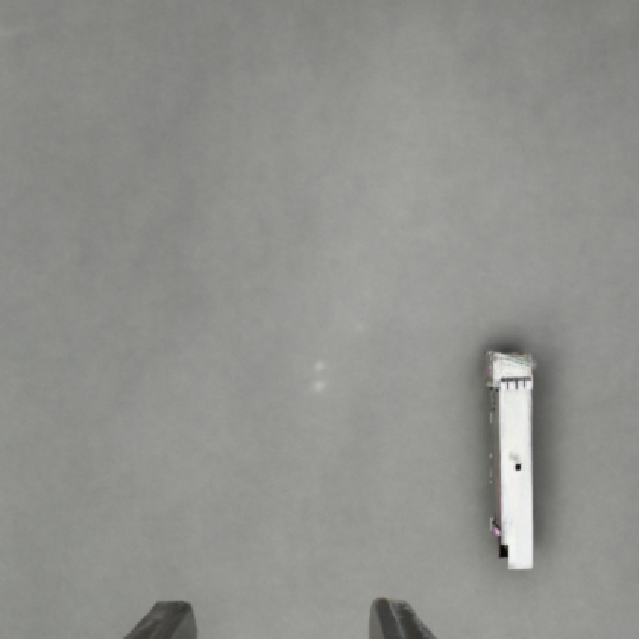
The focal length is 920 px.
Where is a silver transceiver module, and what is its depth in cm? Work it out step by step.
Position in the image: (513, 522)
Edges: (509, 353), (509, 568)
Span in the image = 568 − 353 = 215 px
Physical span ≈ 5.6 cm
Depth = focal length × physical span ÷ span in the image = 920 × 5.6 ÷ 215 = 24.0 cm
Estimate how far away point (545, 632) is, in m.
0.26
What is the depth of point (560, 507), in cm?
25.2
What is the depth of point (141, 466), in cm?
24.9
